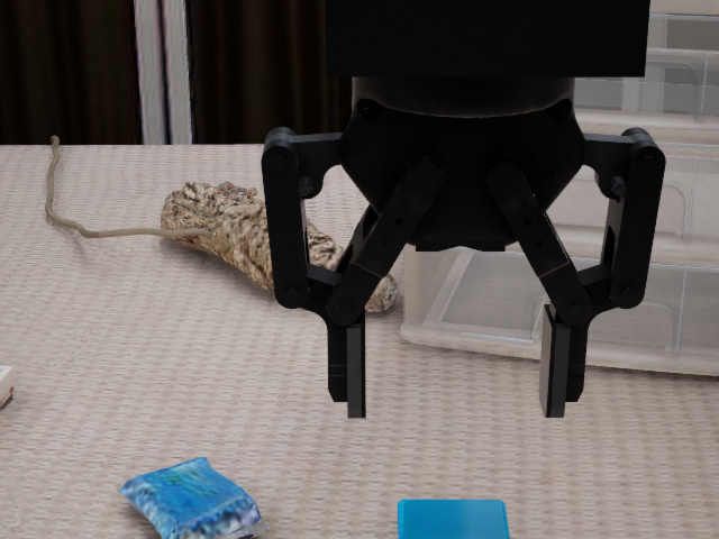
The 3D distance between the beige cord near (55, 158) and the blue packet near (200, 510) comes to 53.3 centimetres.
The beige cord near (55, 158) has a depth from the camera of 104.2 centimetres.
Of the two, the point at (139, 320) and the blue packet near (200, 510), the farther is the point at (139, 320).
